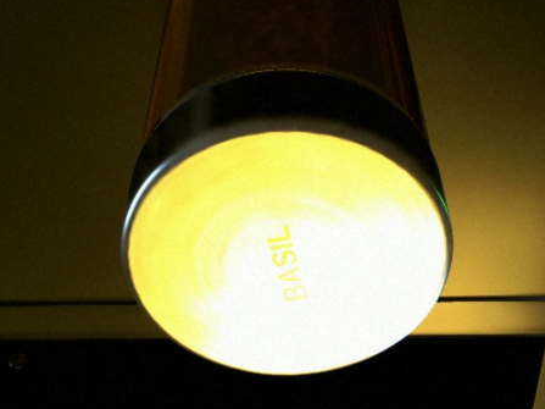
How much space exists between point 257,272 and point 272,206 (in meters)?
0.011

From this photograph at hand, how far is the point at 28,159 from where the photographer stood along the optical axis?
0.765 ft

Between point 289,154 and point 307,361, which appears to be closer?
point 289,154

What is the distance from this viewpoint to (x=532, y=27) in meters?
0.212

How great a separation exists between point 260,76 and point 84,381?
345mm

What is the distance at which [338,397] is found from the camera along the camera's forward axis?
0.440 meters

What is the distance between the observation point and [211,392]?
443 millimetres

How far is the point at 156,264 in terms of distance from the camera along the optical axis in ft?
0.436

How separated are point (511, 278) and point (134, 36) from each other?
114 millimetres

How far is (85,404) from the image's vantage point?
439 millimetres

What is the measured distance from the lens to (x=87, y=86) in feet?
0.726

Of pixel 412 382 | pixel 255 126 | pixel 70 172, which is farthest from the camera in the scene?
pixel 412 382

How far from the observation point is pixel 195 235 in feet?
0.426

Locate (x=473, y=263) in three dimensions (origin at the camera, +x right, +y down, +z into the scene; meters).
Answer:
(0.051, 0.015, 0.252)

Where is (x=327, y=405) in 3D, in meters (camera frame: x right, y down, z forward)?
(0.024, 0.088, 0.436)

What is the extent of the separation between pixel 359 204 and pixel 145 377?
0.341 m

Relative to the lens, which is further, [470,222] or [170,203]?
[470,222]

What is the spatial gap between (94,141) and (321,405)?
0.238 meters

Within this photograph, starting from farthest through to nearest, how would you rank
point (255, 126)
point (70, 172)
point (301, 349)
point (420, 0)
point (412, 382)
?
point (412, 382)
point (70, 172)
point (420, 0)
point (301, 349)
point (255, 126)

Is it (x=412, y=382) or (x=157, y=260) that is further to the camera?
(x=412, y=382)

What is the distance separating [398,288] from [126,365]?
0.339 metres

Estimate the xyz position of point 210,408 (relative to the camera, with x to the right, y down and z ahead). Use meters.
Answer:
(-0.027, 0.089, 0.436)

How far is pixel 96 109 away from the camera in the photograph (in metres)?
0.225
